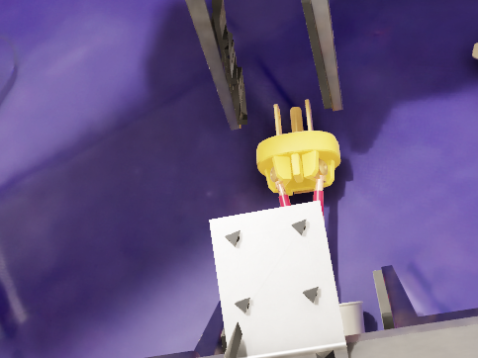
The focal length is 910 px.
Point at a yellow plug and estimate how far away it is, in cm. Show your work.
Location: (322, 150)
Edge pixels: (256, 153), (337, 141)
Apparent size = √((337 − 256)² + (153 − 141)²) = 82 px
Real size ≈ 3.2 cm
Depth = focal length × real size / apparent size = 910 × 3.2 / 82 = 35.5 cm
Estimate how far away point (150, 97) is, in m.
0.413
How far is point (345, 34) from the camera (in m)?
0.400
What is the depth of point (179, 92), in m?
0.410
